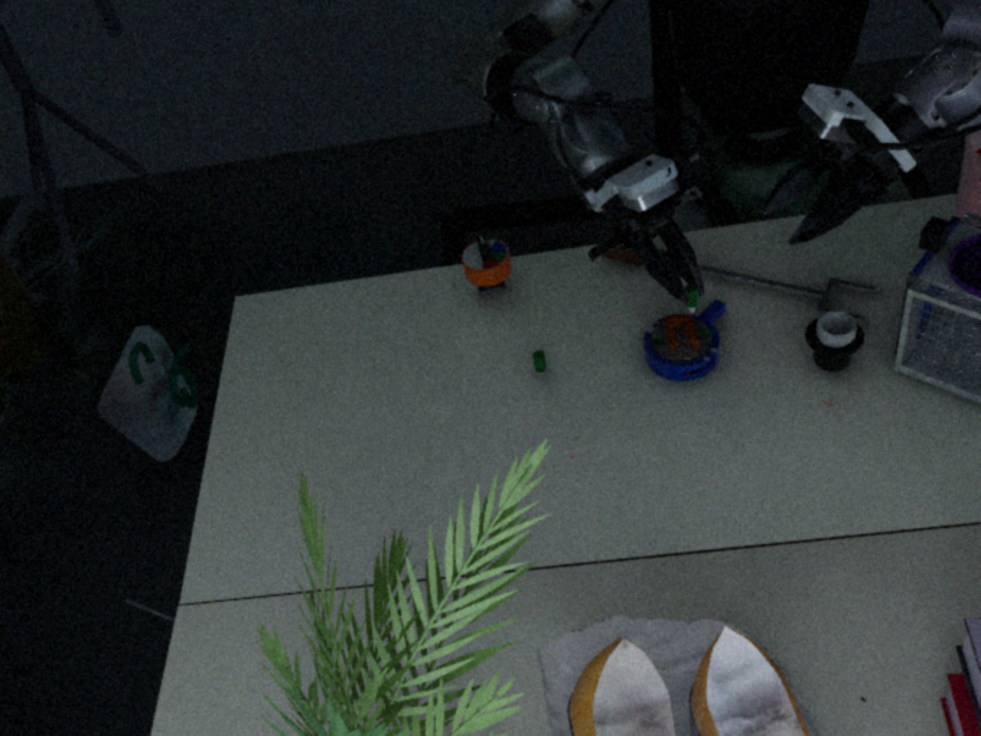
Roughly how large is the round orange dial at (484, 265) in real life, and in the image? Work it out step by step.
Real size ~ 4.8 cm
Edge pixels: (464, 271), (510, 259)
Size in the image = sqrt((510 - 464)**2 + (271 - 259)**2) = 48 px
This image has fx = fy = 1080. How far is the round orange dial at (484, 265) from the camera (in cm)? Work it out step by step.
Depth = focal length * real size / size in the image = 1080 * 4.8 / 48 = 108.0 cm
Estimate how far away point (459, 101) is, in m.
2.86
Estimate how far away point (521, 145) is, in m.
2.67
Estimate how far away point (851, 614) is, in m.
0.81
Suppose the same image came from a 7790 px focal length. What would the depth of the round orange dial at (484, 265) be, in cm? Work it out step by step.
Depth = focal length * real size / size in the image = 7790 * 4.8 / 48 = 779.0 cm
